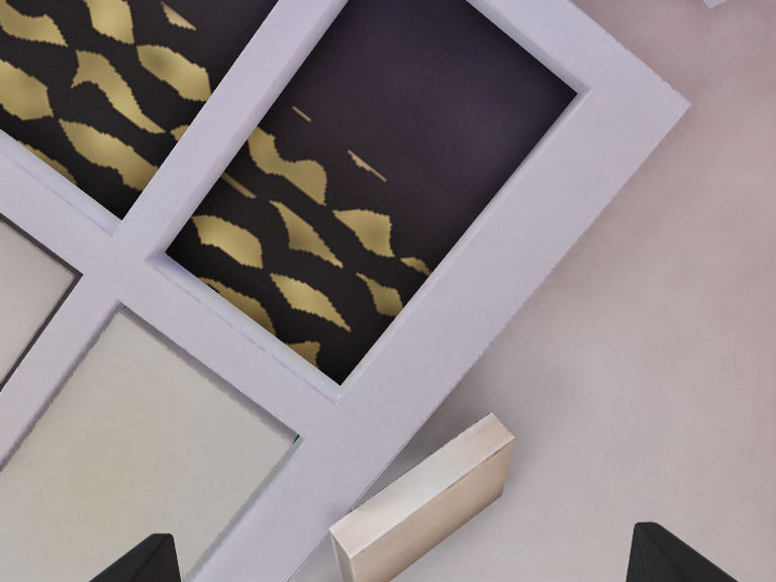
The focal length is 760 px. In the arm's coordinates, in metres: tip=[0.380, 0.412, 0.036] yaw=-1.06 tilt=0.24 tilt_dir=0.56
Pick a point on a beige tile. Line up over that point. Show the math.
Beige tile: pixel (384, 528)
Going straight down, the gripper lands at: (405, 400)
Offset right in the image ≈ -0.005 m
Offset up in the image ≈ -0.032 m
Image right, in the arm's axes = (cos(yaw), sin(yaw)) = (cos(-1.06), sin(-1.06)) = (0.489, -0.872)
Image up, in the arm's axes = (-sin(yaw), cos(yaw)) = (0.872, 0.489)
Move = offset right × image right + offset up × image up = -0.005 × (0.489, -0.872) + (-0.032) × (0.872, 0.489) = (-0.030, -0.011) m
New position = tip + move = (0.380, 0.412) + (-0.030, -0.011) = (0.350, 0.401) m
Length of the move = √((-0.030)² + (-0.011)²) = 0.032 m
Already lined up (within 0.02 m)? 0.032 ≥ 0.02, so no
